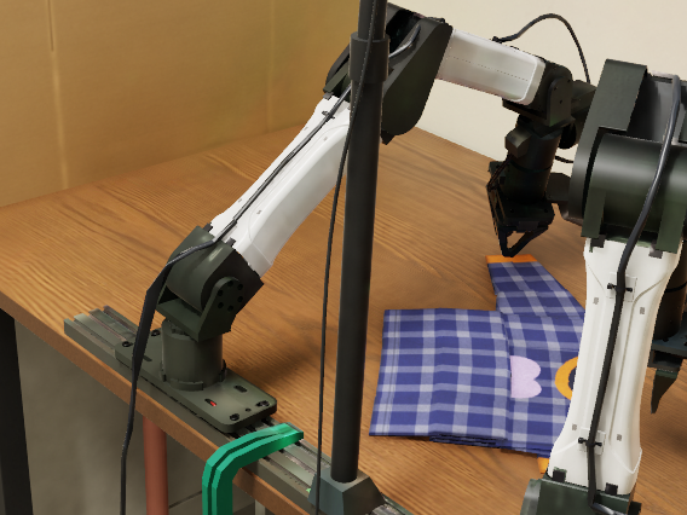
> Guess how far the spot at x=657, y=214 is from the lens. Answer in m.
The spot at x=657, y=214 sits about 0.88m away.
> Is distance camera to the spot at x=24, y=166 smaller than 4m? Reply YES or NO.
YES
> How far from the spot at x=509, y=3 is the spot at x=184, y=236 in m?
I'd say 0.60m.
> How do the spot at x=444, y=304 and the spot at x=99, y=400 compare, which is closer to the camera?
It looks like the spot at x=444, y=304 is nearer.
> Compare the depth of the spot at x=179, y=422 and the spot at x=184, y=236; which is closer to the camera?
The spot at x=179, y=422 sits closer.
> The spot at x=444, y=304 is how far from the spot at x=179, y=422 in m?
Looks like 0.40m.
> Tell me the distance from the viewpoint to the spot at x=509, y=3. Answer in m.
1.91m from the camera.
